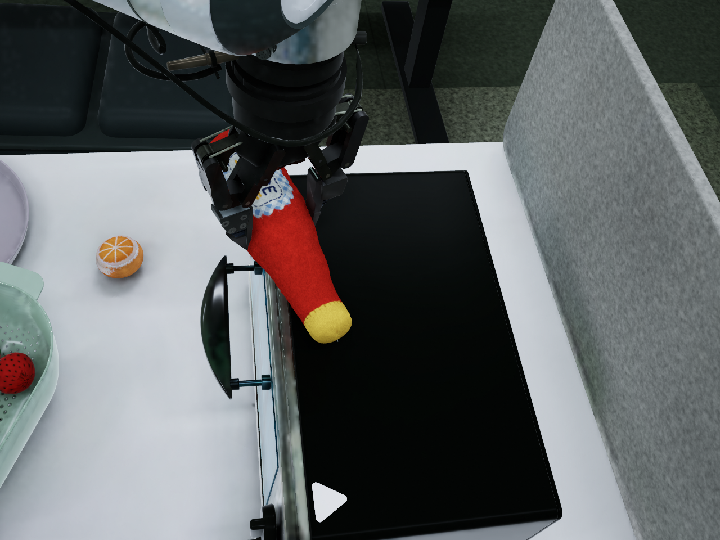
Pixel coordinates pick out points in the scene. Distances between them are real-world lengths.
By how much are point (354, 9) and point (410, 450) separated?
35.4 cm

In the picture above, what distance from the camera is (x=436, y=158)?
1.052 metres

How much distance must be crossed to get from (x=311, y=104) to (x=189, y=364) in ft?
1.511

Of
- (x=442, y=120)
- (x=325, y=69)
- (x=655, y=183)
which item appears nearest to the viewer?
(x=325, y=69)

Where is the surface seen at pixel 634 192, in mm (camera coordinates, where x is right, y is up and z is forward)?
(287, 81, 734)

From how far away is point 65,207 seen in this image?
930 millimetres

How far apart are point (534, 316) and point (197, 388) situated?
437mm

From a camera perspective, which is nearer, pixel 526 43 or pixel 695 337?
pixel 695 337

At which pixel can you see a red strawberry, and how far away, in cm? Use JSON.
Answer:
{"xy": [16, 376], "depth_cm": 75.4}

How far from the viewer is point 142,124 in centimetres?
158.2

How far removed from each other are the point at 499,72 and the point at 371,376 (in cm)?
162.7

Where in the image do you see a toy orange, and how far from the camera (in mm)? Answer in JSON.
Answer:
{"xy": [127, 260], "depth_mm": 856}

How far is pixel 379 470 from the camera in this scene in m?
0.579

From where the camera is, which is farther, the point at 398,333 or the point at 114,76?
the point at 114,76

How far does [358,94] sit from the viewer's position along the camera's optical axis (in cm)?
46.9

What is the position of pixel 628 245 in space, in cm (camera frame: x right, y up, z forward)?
(28.7, 2.6, 75.2)

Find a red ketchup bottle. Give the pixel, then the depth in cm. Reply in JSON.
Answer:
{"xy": [309, 286], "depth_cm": 59.1}

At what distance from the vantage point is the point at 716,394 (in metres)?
0.628

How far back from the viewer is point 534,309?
927mm

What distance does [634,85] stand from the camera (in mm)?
722
